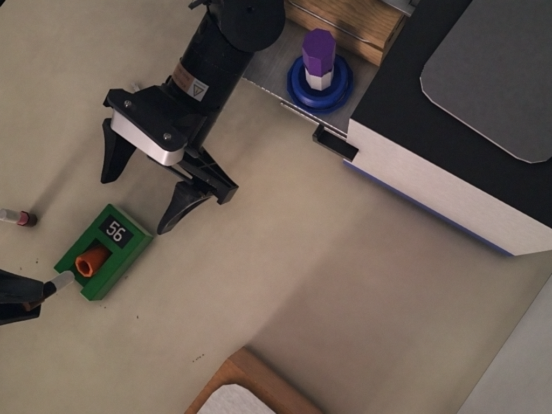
The spot at (340,267) is at a depth of 603 mm.
The camera sees the purple octagonal cylinder at (313,52) at a depth of 480 mm.
The camera sees the spot at (28,185) at a depth of 646 mm.
Behind the spot at (525,186), at a greater camera distance, sits the vial at (67,276), by 136 mm.
Comparing the spot at (97,321) and the spot at (345,21), the more distant object is the spot at (97,321).
